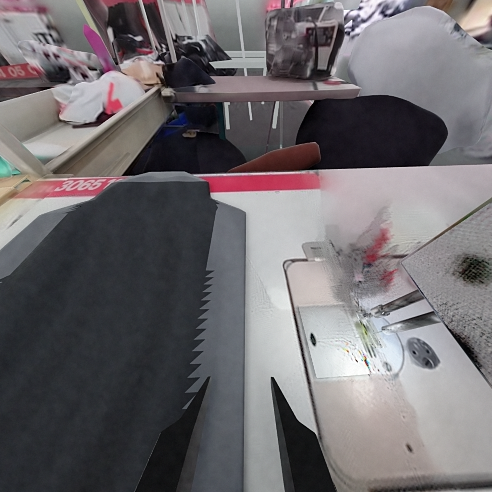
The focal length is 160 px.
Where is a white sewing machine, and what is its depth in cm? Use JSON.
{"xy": [448, 277], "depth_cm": 7.1}
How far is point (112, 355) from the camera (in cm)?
14.3
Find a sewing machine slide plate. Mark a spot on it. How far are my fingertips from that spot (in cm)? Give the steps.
Where the fingertips would meet: at (240, 376), depth ≈ 9.6 cm
Sewing machine slide plate: at (343, 358), depth ≈ 14.5 cm
Ahead = object depth − fingertip depth = 14.5 − 9.6 = 4.9 cm
Right of the fingertips ≈ 9.4 cm
Down from the fingertips ≈ 2.5 cm
Distance = √(ahead² + right² + down²) = √(4.9² + 9.4² + 2.5²) = 10.9 cm
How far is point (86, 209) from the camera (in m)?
0.266
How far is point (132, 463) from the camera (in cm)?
10.5
